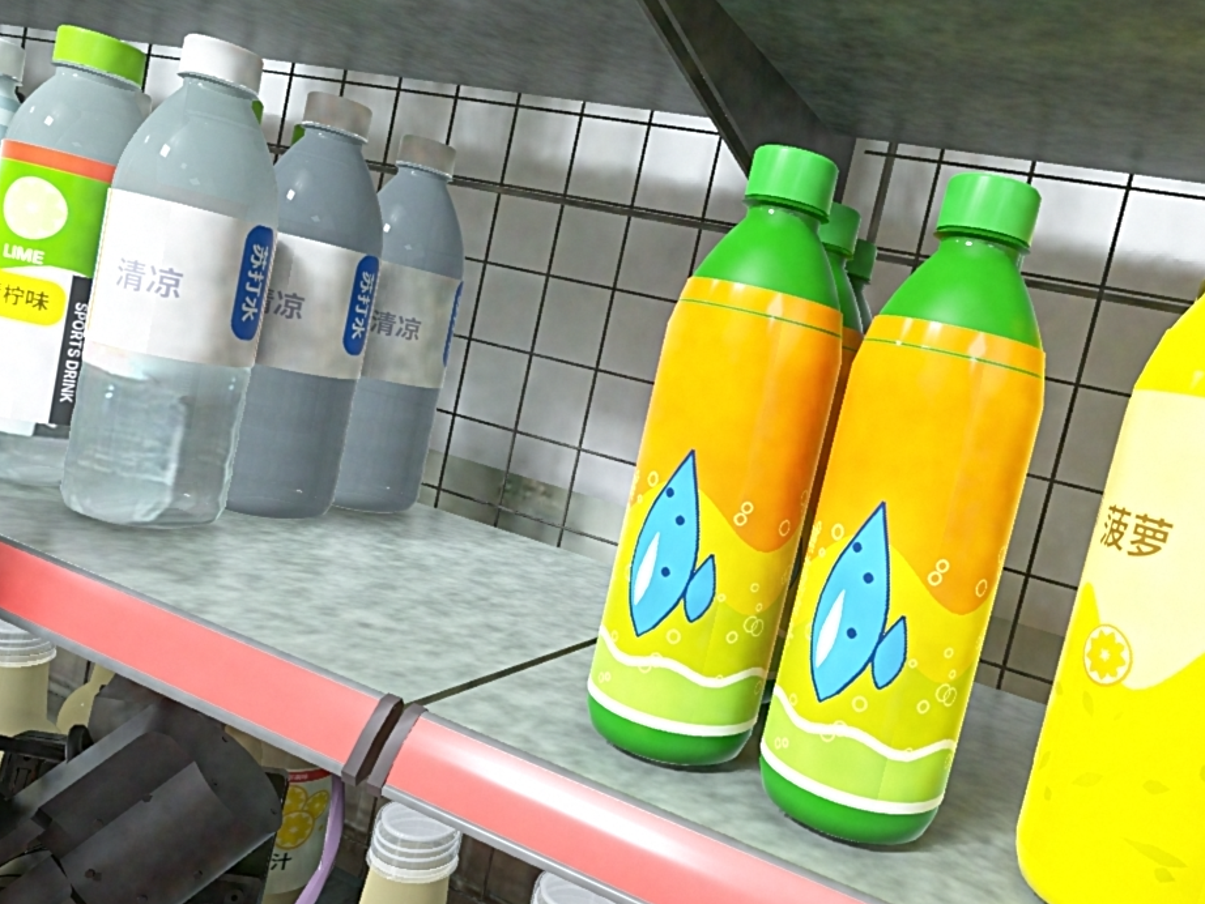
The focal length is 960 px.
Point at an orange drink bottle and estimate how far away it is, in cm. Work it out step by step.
Position in the image: (839, 741)
Opposite edges: (835, 835), (1000, 176)
Apparent size = √((1000 - 835)² + (835 - 176)²) = 679 px
Actual size ≈ 21.1 cm
Depth = focal length · actual size / apparent size = 960 · 21.1 / 679 = 29.8 cm
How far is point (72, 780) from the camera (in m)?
0.370
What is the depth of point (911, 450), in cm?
29.0
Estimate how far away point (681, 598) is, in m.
0.320
